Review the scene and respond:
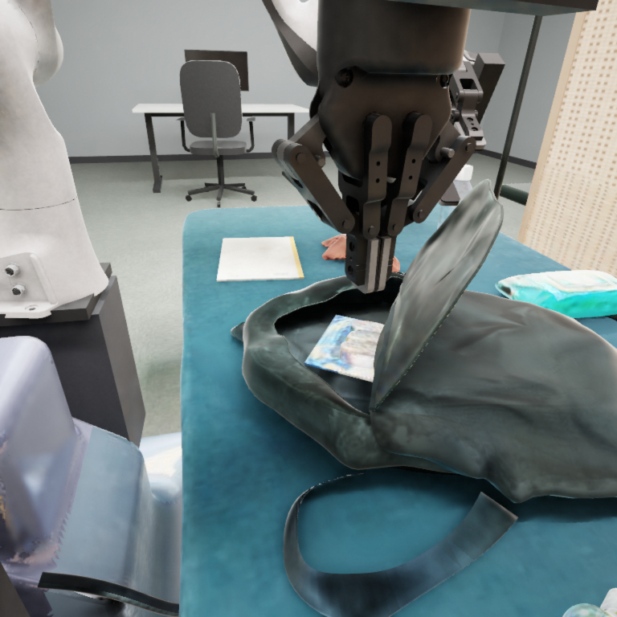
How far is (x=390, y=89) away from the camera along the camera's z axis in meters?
0.22

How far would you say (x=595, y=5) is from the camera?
173 mm

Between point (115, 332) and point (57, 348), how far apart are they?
92 millimetres

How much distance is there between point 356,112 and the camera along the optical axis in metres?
0.22

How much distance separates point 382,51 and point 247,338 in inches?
13.79

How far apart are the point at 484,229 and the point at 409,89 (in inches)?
6.78

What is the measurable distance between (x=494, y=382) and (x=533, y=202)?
131.4 cm

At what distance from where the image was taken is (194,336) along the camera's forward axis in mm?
584

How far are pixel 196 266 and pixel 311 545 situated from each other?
1.872 ft

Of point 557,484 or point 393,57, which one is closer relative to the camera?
point 393,57

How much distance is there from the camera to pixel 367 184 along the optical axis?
236 mm

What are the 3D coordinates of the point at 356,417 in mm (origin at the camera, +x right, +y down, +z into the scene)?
(39, 88, 349)

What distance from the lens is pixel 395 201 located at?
254 mm

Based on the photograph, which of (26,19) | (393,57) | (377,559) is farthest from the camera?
(26,19)

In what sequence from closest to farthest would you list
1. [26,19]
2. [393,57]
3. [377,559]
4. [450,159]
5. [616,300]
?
[393,57] < [450,159] < [377,559] < [26,19] < [616,300]

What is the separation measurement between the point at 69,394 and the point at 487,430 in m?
0.63

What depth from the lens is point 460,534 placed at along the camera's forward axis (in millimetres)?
321

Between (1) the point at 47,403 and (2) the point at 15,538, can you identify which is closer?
(2) the point at 15,538

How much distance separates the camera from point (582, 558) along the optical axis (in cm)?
32.3

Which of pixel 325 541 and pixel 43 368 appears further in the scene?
pixel 43 368

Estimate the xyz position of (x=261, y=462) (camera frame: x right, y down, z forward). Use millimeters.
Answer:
(-43, 142, 398)

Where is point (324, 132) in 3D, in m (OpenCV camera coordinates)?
(0.008, -0.091, 0.223)

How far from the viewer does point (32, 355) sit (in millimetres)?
503
